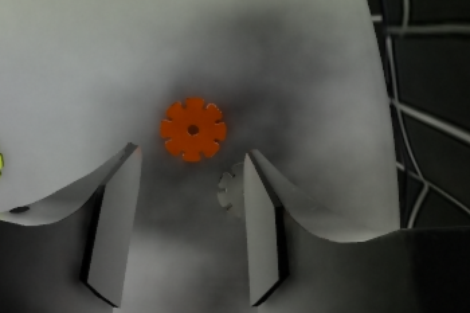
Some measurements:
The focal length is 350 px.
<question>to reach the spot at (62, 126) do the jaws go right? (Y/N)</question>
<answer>N</answer>
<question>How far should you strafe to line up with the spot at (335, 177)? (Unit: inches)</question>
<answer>right 3.1 in</answer>
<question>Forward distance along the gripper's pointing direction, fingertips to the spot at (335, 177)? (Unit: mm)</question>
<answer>9 mm</answer>
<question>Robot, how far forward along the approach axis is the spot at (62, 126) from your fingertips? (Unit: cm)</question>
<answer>2.0 cm</answer>
